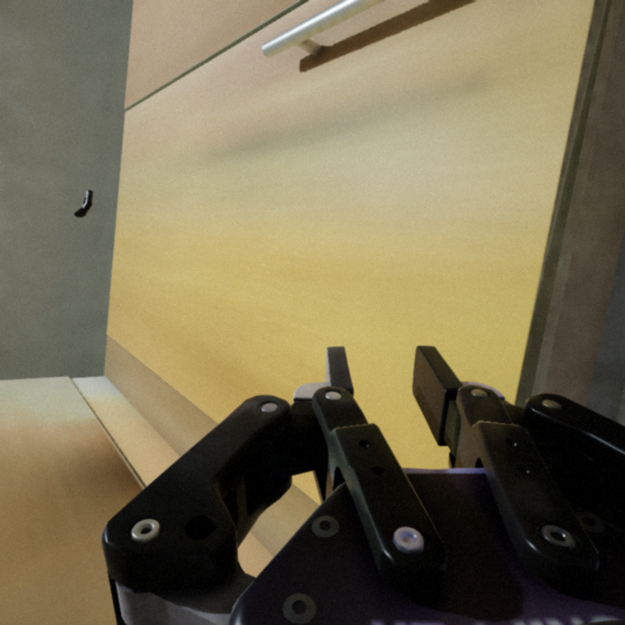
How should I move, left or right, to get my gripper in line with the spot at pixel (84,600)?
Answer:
Left
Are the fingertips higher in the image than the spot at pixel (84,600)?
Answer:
Yes
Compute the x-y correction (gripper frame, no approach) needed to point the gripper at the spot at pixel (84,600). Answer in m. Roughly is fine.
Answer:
0.19 metres to the left; 0.22 metres down
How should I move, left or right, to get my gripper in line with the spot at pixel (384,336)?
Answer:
Right
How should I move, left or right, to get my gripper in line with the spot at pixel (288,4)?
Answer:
Left
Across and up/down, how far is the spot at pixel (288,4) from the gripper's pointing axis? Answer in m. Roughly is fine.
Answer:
0.04 metres to the left; 0.22 metres up
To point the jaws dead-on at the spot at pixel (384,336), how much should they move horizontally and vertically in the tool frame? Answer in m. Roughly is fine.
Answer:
0.03 metres to the right; 0.03 metres down
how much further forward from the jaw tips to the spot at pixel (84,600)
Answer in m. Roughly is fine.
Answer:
0.08 metres
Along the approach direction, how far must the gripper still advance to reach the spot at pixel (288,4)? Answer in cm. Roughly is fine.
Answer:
31 centimetres
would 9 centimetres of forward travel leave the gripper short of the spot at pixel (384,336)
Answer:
Yes
